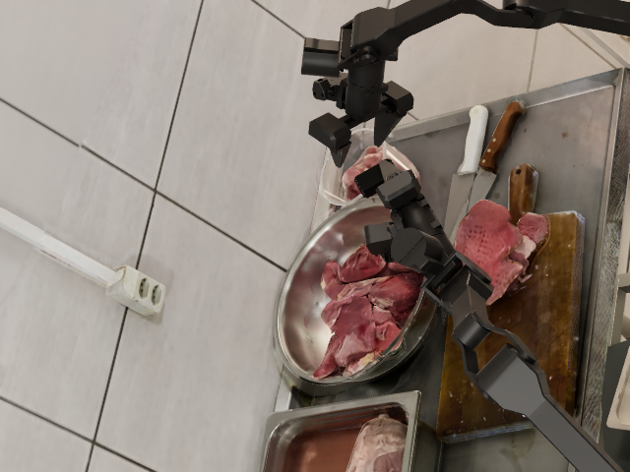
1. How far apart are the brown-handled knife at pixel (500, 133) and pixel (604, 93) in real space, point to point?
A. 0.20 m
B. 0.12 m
A
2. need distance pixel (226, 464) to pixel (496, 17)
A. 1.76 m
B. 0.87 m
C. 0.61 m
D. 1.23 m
B
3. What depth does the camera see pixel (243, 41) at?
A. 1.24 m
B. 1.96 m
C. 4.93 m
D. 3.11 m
D
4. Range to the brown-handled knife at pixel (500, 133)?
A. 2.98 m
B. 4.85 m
A
